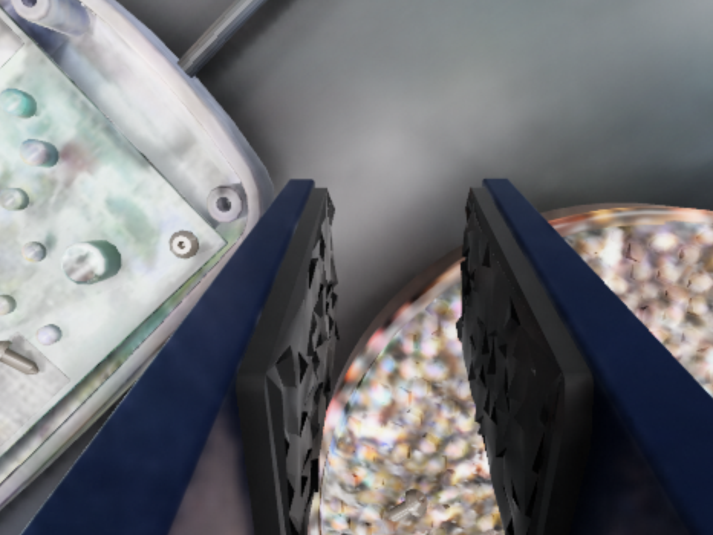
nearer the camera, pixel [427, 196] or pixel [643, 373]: Pixel [643, 373]
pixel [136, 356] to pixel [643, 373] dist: 10 cm
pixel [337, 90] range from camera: 13 cm
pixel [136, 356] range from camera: 12 cm
